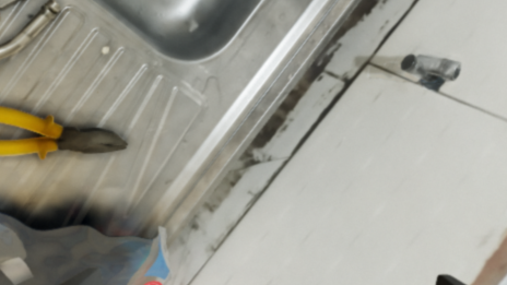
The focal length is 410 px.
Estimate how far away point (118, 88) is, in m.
0.498
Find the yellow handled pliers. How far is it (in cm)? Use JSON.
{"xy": [102, 139], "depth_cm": 50.0}
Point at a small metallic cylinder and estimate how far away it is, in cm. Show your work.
Location: (435, 69)
Endpoints: (401, 67), (456, 77)
Size in the image = sqrt((456 - 401)^2 + (77 - 67)^2) = 56 px
Real size ≈ 6.5 cm
Distance = focal length * real size / size in the image = 410 * 6.5 / 56 = 47.6 cm
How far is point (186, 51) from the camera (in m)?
0.553
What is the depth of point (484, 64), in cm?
49.7
